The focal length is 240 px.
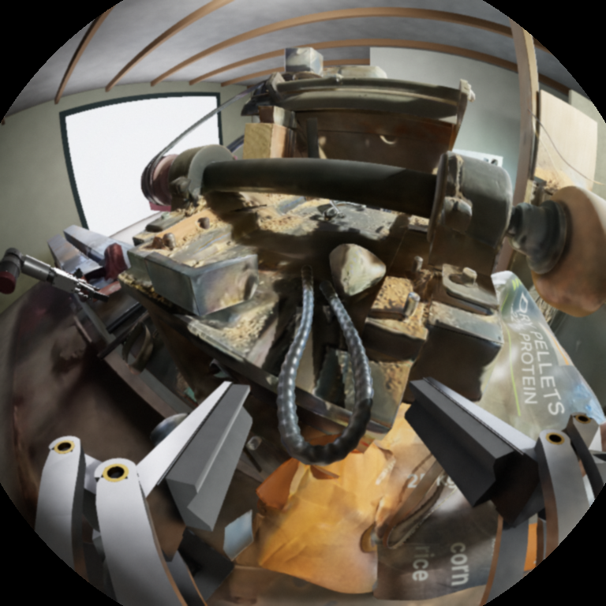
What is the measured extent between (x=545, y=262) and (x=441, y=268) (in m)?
0.112

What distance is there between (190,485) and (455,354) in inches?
6.02

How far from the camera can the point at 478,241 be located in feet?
0.519

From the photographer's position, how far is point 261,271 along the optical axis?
22.9 cm

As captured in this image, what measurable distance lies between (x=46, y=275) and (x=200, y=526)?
0.780 m

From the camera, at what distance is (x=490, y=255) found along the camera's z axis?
0.156 m

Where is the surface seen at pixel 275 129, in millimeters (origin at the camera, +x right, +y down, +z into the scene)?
(-40, -255, 291)

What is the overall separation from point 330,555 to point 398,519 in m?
0.102

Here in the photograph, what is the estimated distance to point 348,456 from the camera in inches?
10.41

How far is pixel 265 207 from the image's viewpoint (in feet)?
1.094

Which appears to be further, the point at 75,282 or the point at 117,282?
the point at 117,282

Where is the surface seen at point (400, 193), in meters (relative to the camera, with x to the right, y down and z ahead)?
(0.088, -0.098, 0.192)

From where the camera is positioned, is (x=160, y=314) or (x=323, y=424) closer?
(x=160, y=314)

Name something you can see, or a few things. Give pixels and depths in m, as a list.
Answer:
- thick metal cylinder [415, 194]: 0.185 m
- orange bag [286, 534]: 0.217 m

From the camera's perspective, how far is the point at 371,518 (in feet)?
0.761

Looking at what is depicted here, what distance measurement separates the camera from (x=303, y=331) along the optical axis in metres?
0.147

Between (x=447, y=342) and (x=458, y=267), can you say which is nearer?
(x=447, y=342)

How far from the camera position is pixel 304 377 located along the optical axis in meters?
0.137
